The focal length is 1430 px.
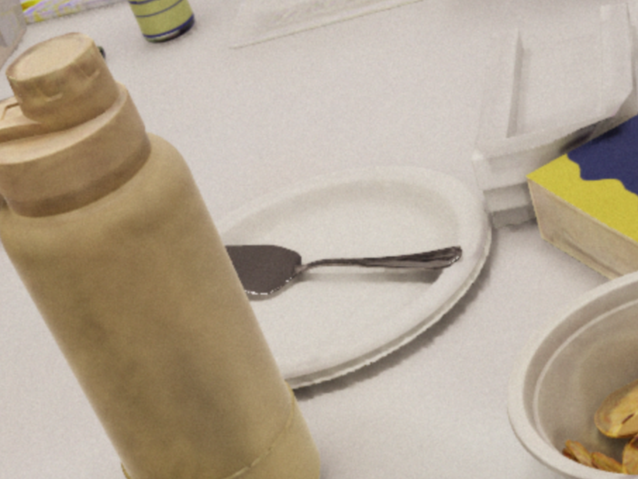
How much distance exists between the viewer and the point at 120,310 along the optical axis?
63.6cm

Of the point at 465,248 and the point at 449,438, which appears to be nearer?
the point at 449,438

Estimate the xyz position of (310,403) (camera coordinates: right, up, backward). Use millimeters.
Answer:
(-5, -92, -802)

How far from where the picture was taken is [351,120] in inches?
42.34

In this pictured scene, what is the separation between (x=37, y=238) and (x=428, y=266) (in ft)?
0.958

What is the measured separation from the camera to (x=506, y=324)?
80.2cm

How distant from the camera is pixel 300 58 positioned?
119.9 cm

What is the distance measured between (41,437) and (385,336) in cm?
22.1

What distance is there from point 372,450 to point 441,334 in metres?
0.096

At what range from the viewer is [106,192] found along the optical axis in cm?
62.2

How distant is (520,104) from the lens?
0.953 meters

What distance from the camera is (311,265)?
2.948ft

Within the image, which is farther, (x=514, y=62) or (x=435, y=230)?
(x=514, y=62)

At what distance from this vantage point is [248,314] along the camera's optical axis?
0.687 meters

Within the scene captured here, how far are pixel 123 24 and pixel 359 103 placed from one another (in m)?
0.390

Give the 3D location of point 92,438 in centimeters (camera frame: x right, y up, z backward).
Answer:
(-13.3, -11.7, -84.4)

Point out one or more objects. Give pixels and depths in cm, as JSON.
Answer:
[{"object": "cream water bottle", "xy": [173, 336], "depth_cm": 64.8}]
